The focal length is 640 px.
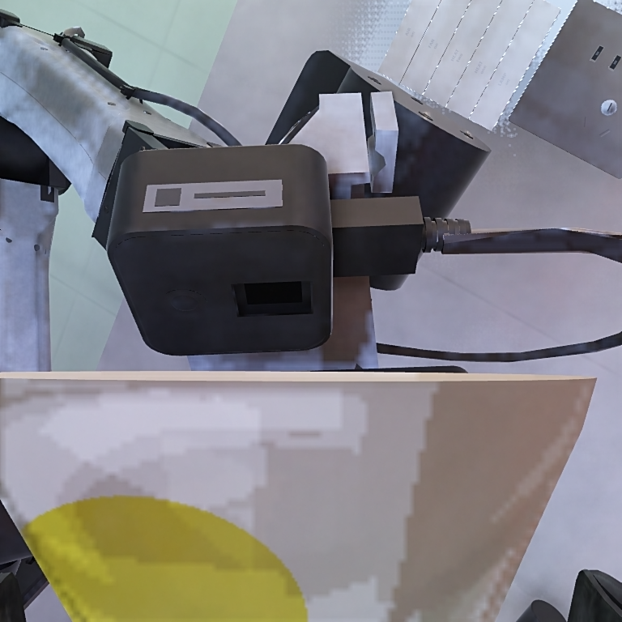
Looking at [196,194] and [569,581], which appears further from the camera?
[569,581]

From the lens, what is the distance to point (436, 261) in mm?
491

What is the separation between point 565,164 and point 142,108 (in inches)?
11.34

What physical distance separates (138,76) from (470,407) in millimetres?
947

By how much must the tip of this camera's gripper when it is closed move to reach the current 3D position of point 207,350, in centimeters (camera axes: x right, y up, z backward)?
(-2.1, 3.4, -5.3)

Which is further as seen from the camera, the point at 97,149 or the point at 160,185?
the point at 97,149

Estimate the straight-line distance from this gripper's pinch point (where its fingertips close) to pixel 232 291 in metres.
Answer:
0.06

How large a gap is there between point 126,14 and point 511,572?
38.04 inches

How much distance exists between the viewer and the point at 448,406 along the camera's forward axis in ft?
0.20

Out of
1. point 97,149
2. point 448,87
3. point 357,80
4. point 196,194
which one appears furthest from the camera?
point 448,87

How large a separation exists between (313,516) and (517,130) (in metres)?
0.43

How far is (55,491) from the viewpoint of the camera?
0.07 m

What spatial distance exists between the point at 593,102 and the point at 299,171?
1.228 ft

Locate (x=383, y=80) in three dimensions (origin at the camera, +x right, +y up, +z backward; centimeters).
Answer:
(2.7, 8.6, -23.8)

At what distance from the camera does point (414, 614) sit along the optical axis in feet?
0.24

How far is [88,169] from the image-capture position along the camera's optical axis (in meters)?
0.32

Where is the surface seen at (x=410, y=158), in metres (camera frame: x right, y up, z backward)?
(0.031, 0.048, -0.201)

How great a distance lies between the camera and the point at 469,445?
0.06m

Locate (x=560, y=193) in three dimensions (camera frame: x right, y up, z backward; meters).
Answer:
(0.176, 0.083, -0.452)

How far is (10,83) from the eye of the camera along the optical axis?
0.38m

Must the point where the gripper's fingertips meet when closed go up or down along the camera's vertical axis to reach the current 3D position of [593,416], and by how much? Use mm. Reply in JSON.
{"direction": "down", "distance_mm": 37}

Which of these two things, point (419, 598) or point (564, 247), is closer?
point (419, 598)

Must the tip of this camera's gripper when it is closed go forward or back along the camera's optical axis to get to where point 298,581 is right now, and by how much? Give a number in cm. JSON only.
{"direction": "back", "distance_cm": 2.0}

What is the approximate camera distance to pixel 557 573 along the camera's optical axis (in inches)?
20.78

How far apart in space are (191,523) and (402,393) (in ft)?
0.09

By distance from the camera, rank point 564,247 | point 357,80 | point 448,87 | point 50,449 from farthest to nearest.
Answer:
point 448,87 > point 357,80 > point 564,247 > point 50,449

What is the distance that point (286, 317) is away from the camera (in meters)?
0.14
